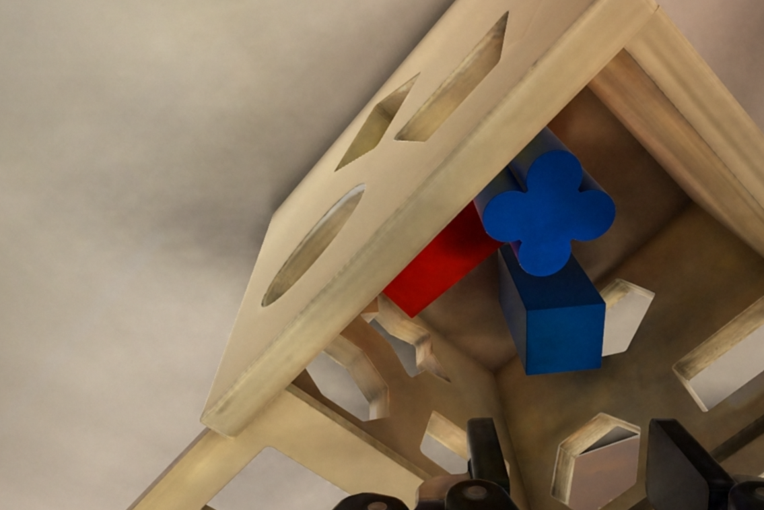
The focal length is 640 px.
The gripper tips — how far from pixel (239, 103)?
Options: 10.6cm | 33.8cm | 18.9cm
18.9cm
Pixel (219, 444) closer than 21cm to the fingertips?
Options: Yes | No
Yes
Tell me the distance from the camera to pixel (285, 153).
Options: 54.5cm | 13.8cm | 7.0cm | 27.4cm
27.4cm
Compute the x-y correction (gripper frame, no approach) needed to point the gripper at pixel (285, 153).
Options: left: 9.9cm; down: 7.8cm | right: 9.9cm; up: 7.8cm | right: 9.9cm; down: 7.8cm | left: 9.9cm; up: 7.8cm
left: 9.9cm; up: 7.8cm
